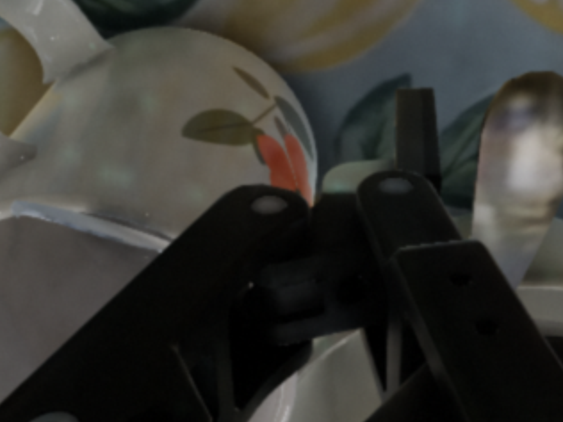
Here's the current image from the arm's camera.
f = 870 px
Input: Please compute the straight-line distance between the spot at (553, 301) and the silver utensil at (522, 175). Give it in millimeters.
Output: Roughly 126 millimeters
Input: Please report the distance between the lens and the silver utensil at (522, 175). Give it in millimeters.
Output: Roughly 159 millimeters
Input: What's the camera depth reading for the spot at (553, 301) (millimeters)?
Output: Roughly 272 millimeters
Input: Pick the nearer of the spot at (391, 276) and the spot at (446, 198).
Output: The spot at (391, 276)
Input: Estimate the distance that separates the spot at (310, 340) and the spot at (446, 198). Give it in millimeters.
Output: Roughly 140 millimeters
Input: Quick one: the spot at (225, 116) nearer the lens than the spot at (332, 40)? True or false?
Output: True
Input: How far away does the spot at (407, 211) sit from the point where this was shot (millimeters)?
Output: Roughly 120 millimeters
